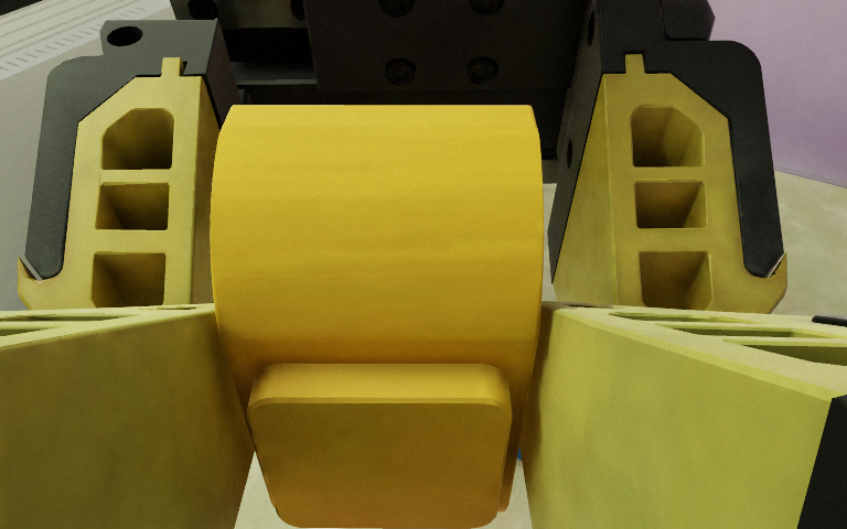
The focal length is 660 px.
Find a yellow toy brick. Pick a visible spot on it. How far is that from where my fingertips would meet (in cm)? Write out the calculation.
Where the fingertips would meet: pixel (389, 350), depth ≈ 8.5 cm
Yellow toy brick: pixel (427, 346), depth ≈ 6.5 cm
Forward = object depth − fingertip depth = 6.5 − 8.5 = -2.0 cm
Right of the fingertips ≈ 0.5 cm
Down from the fingertips ≈ -0.3 cm
Distance = √(forward² + right² + down²) = √((-2.0)² + 0.5² + (-0.3)²) = 2.1 cm
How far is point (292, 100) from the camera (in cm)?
13.9
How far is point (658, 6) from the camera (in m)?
0.108
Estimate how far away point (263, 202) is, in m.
0.062
